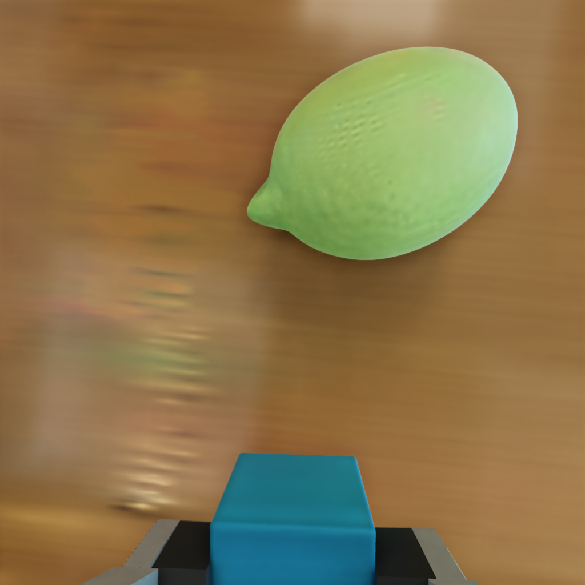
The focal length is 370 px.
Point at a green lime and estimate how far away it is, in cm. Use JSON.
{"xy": [395, 144], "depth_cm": 6.8}
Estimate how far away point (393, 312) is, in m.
0.116
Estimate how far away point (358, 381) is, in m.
0.117
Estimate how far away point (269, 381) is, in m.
0.118
